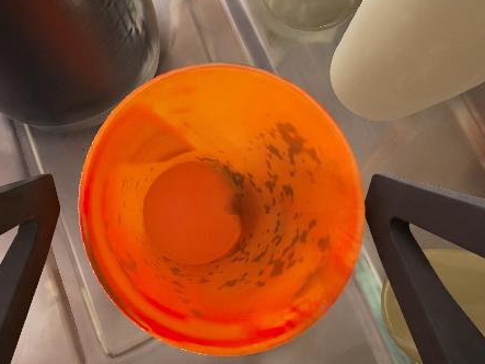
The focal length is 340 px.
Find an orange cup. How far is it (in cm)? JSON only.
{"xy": [195, 239], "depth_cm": 20.3}
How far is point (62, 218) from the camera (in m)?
0.207
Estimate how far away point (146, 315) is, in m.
0.093
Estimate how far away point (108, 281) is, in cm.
9.0
